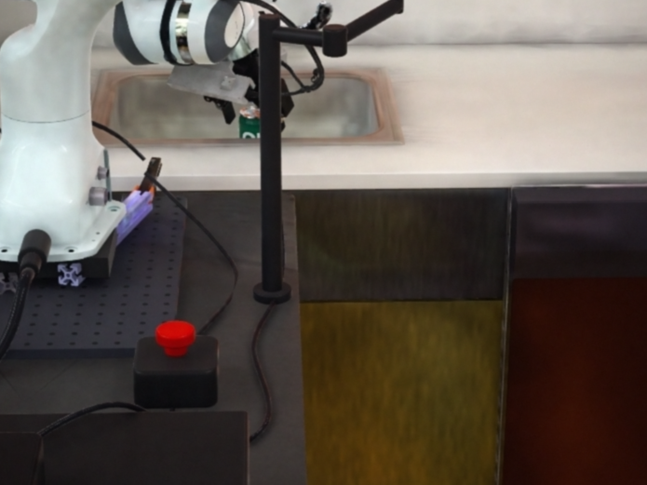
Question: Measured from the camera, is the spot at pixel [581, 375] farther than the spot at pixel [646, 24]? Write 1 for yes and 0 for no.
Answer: 0

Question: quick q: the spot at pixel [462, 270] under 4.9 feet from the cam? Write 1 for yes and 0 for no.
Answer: 0

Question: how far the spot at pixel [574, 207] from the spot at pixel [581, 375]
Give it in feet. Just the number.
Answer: 1

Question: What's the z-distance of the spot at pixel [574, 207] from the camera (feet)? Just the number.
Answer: 8

